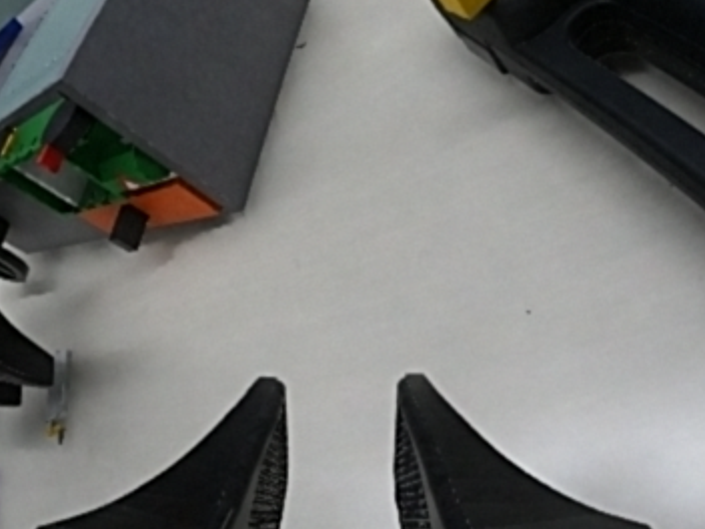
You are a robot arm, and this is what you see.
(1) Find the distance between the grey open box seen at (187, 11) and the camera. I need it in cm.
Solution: Approximately 29.1 cm
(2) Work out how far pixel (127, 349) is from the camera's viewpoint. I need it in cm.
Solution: Approximately 33.4 cm
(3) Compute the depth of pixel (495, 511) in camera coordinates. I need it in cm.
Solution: Approximately 6.8 cm
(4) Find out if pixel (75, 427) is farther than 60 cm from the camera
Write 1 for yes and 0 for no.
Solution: 0
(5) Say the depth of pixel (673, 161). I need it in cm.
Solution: Approximately 15.3 cm
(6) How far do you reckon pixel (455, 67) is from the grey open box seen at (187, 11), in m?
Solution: Approximately 0.146 m
